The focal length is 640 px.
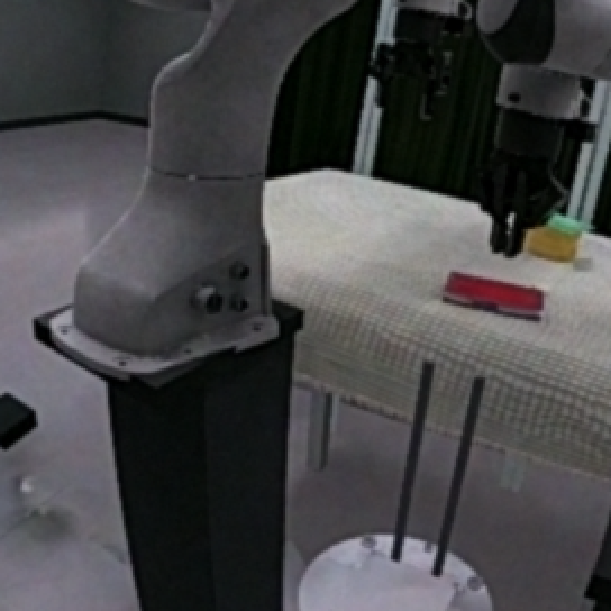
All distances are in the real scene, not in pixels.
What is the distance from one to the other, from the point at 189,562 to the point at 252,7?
21.80 inches

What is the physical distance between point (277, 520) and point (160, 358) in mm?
325

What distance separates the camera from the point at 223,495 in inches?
24.81

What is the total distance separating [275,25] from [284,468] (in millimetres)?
477

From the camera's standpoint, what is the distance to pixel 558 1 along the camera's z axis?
1.569 ft

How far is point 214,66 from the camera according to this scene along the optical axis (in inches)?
19.26

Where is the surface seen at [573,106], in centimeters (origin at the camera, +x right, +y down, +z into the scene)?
(28.8, -22.1, 63.6)

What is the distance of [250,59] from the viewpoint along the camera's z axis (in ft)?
1.610

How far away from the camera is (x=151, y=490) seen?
0.661 meters

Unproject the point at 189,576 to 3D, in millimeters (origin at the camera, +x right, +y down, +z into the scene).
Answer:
(-142, 300, 679)

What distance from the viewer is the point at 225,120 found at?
1.682 feet

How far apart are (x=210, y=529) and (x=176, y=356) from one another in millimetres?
209

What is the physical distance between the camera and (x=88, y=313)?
1.721 ft

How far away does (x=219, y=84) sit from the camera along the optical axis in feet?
1.631

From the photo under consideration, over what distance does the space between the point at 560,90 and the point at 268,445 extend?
0.491 metres

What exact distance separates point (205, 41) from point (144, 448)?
394mm

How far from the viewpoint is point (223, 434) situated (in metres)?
0.603

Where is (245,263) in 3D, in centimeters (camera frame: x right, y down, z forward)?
(-5.3, -3.6, 56.6)
